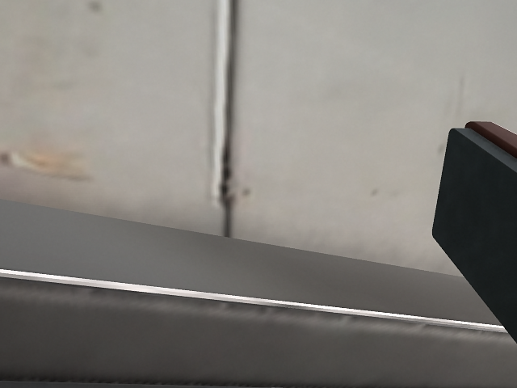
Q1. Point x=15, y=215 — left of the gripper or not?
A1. Yes

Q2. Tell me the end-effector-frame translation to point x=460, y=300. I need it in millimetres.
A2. 78 millimetres to the right, then 63 millimetres down, then 49 millimetres forward

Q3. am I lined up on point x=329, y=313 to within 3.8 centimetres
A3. No

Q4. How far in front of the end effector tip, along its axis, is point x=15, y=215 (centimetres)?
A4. Approximately 0.9 centimetres

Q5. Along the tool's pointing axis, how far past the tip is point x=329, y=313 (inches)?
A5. Approximately 0.4 inches

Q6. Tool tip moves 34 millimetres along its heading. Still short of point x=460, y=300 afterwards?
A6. Yes

